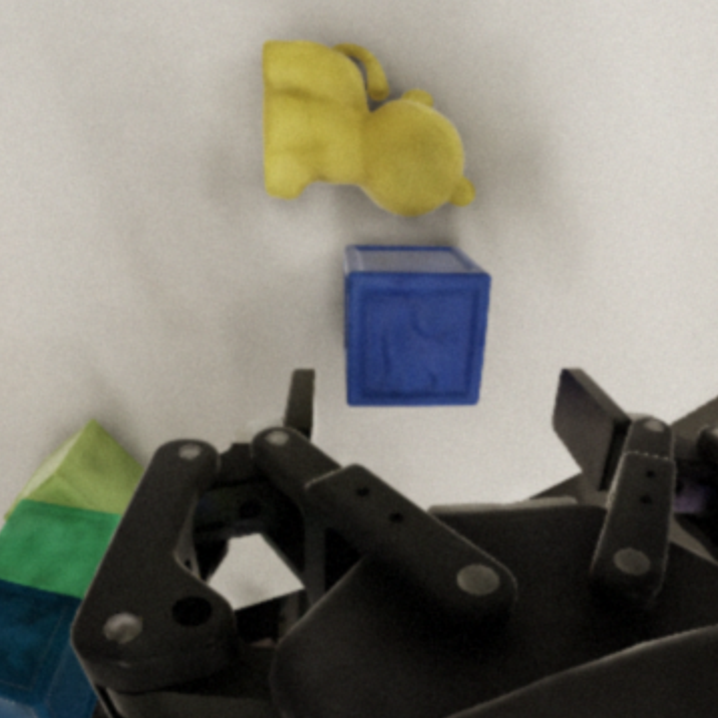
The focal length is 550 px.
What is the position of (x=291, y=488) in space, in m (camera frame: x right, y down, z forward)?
(-0.013, 0.024, 0.100)

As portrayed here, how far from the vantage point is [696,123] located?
0.738 ft

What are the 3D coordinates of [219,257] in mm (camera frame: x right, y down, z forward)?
(-64, -46, 241)

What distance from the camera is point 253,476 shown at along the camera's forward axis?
0.111 meters

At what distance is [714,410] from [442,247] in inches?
43.42

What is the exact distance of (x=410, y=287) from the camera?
19.4cm

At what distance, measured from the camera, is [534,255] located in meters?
0.249

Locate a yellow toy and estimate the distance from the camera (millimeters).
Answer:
(321, 127), 193 millimeters

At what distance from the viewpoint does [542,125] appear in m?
0.225

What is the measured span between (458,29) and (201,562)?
22.5cm

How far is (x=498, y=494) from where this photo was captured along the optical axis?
30.2 centimetres

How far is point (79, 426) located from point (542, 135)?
10.99 inches

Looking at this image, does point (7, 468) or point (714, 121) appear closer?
point (714, 121)

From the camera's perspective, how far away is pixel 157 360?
25.8 cm

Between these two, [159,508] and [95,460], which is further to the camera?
[95,460]

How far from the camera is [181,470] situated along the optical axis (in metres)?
0.102

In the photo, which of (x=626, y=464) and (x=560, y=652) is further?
(x=626, y=464)

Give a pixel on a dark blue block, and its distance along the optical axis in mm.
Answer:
(43, 692), 138 mm

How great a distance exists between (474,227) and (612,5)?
0.133 metres
